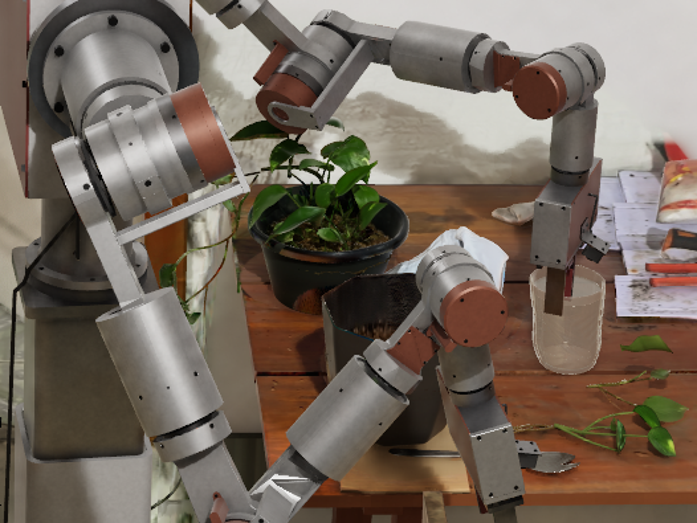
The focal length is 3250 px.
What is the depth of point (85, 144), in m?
3.129
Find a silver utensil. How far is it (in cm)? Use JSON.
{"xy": [547, 465], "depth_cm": 376.5}
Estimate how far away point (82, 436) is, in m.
3.626
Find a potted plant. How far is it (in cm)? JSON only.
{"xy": [347, 216], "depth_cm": 410.4}
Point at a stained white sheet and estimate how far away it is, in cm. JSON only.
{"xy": [630, 261], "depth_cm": 424.3}
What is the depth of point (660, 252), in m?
4.273
